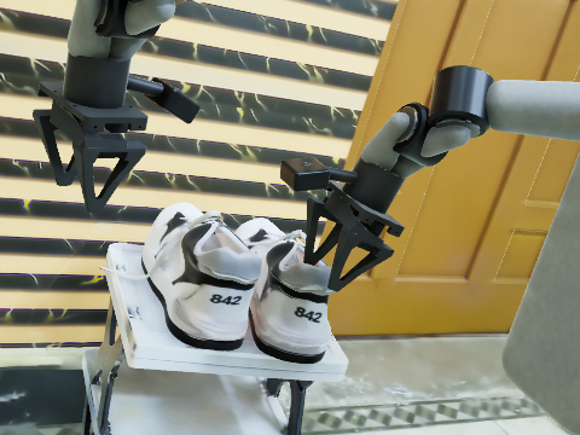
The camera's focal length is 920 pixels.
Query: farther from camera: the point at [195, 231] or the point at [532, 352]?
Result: the point at [195, 231]
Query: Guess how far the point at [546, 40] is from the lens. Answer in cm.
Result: 182.5cm
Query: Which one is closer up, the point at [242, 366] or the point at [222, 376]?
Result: the point at [242, 366]
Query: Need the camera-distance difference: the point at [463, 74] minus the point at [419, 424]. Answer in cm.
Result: -75.4cm
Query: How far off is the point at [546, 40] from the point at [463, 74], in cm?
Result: 97.8cm
